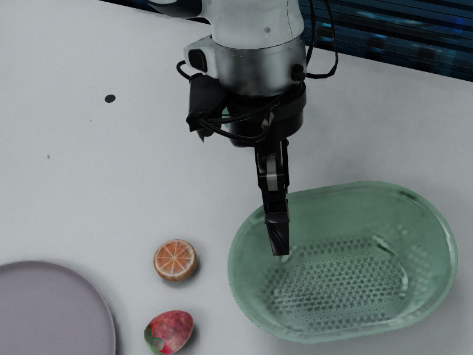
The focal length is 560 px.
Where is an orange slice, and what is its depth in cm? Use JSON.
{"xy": [179, 252], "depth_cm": 72.9}
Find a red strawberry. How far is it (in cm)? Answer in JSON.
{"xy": [162, 332], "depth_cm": 65.0}
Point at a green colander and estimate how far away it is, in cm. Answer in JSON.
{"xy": [339, 251], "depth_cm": 73.6}
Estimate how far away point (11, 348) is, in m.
0.694
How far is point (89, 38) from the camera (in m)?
0.961
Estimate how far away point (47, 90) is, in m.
0.907
